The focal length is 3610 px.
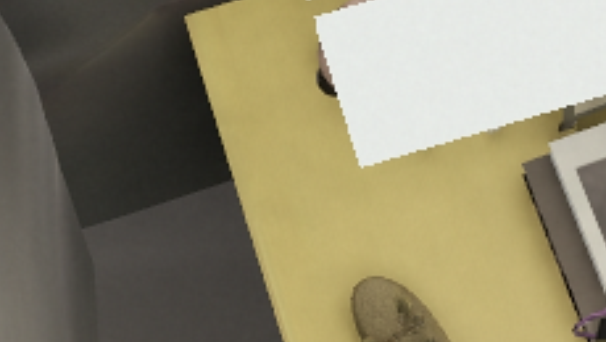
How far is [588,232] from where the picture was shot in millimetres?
4353

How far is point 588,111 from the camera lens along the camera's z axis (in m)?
4.395

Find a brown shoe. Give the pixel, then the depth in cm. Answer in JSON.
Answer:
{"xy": [385, 327], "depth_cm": 438.9}

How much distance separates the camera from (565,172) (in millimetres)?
4381

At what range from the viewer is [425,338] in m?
4.377

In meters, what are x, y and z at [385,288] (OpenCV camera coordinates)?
(0.101, 0.143, 4.418)

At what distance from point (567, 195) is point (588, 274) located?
10.3cm

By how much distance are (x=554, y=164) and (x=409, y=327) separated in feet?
0.891

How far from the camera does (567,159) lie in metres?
4.386

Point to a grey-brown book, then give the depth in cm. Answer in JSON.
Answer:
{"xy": [594, 295], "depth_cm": 436.7}

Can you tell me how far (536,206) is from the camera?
4.452 m

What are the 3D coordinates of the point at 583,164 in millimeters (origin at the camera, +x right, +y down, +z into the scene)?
(341, -8, 4383)

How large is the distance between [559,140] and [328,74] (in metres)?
0.322

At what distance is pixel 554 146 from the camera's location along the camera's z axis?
172.93 inches

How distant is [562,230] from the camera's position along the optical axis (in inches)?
173.09
